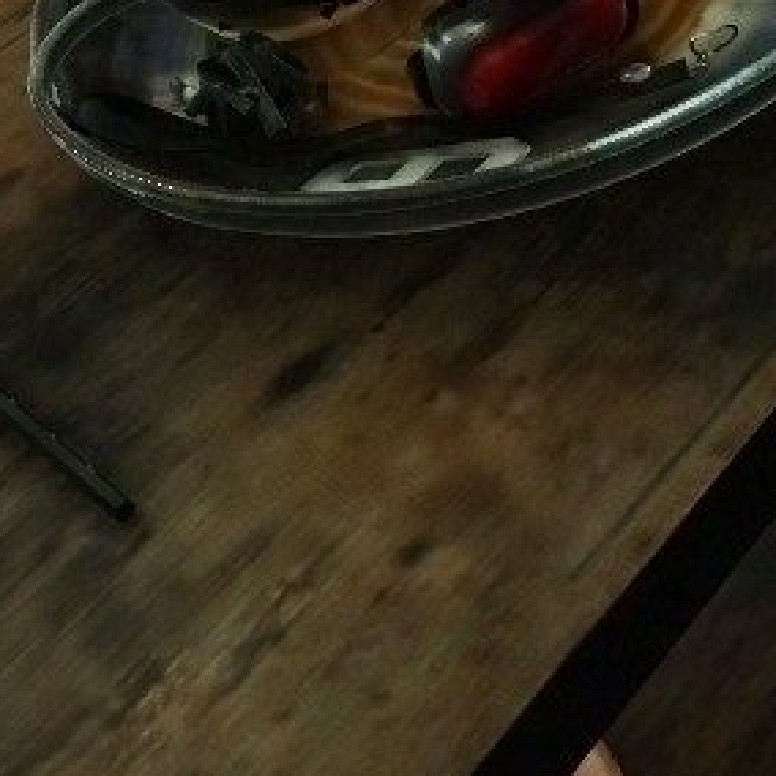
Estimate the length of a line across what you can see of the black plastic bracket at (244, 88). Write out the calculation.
True size ~ 3.6 cm
Edges: (202, 55), (297, 131)
Size in pixels = sqrt((297 - 202)**2 + (131 - 55)**2) = 122 px
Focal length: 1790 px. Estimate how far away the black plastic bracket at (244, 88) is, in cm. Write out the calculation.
Distance = focal length * true size / size in pixels = 1790 * 3.6 / 122 = 52.8 cm
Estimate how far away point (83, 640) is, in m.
0.406
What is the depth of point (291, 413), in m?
0.446
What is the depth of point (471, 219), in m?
0.437
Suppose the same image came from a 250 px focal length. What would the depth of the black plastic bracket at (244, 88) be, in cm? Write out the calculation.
Distance = focal length * true size / size in pixels = 250 * 3.6 / 122 = 7.4 cm
